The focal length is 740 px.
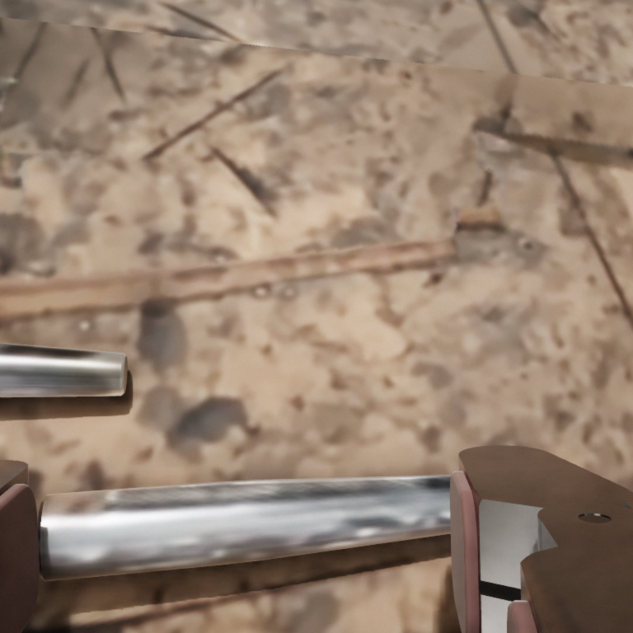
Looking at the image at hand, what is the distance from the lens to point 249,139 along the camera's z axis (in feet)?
0.818

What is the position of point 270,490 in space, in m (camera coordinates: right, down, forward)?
(-0.012, 0.045, 0.190)

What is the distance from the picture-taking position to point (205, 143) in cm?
24.6

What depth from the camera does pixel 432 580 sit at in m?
0.204

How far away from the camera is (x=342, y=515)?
18.9cm

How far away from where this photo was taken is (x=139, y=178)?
238 millimetres

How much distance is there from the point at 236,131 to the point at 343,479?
0.122 metres

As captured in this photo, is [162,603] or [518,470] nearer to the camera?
[518,470]

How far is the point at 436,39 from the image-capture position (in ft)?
0.910

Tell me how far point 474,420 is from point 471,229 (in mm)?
65

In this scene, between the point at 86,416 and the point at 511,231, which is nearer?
the point at 86,416

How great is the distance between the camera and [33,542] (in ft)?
0.542

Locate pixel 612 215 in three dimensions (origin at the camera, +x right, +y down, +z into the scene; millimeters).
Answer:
(103, -35, 258)

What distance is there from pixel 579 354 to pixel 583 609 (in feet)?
0.530

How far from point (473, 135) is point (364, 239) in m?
0.060

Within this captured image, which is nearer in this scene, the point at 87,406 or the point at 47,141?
the point at 87,406

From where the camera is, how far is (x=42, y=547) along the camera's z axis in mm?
174
